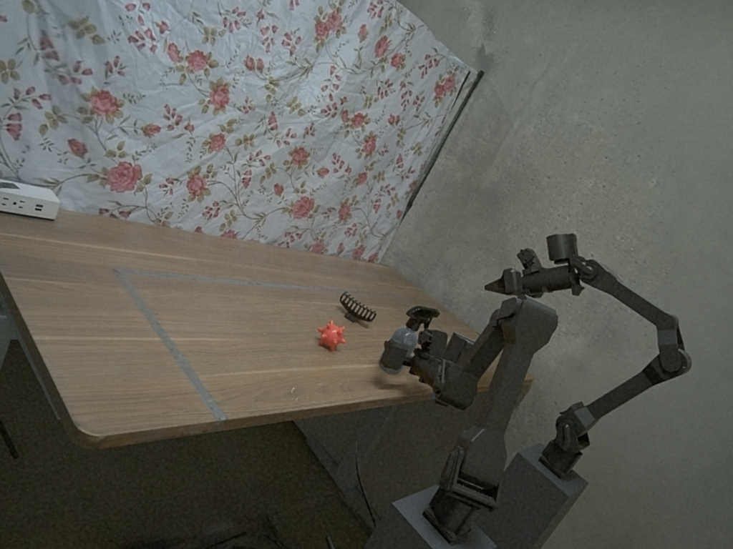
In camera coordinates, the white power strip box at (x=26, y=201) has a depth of 1.2 metres.
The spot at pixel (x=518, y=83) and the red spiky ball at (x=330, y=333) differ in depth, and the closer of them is the red spiky ball at (x=330, y=333).
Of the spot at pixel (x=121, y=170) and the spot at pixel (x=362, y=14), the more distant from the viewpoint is the spot at pixel (x=362, y=14).
